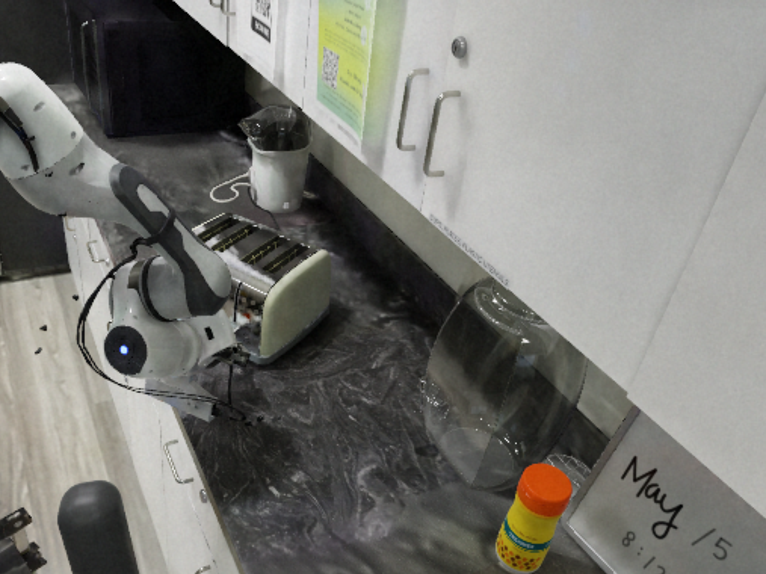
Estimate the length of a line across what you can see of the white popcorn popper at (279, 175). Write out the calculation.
Physical size ≈ 15.1 cm
Edge pixels: (247, 174), (304, 177)
Size in pixels = √((304 - 247)² + (177 - 174)²) = 57 px
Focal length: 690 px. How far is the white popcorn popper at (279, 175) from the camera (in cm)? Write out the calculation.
Distance from the camera = focal length · physical size / size in pixels = 690 · 15.1 / 57 = 182.8 cm
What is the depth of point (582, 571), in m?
1.034
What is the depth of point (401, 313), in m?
1.541
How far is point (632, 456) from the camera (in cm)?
100.4
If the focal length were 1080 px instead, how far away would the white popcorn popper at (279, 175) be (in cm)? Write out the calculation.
Distance from the camera = focal length · physical size / size in pixels = 1080 · 15.1 / 57 = 286.1 cm
